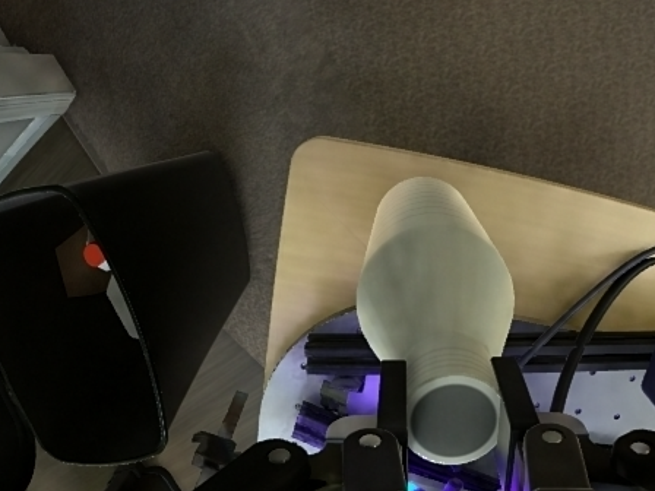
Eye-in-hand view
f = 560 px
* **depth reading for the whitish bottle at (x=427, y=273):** 18.0 cm
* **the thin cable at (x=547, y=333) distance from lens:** 39.4 cm
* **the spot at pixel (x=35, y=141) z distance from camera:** 120.5 cm
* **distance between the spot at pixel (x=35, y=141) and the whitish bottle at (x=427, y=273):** 129.0 cm
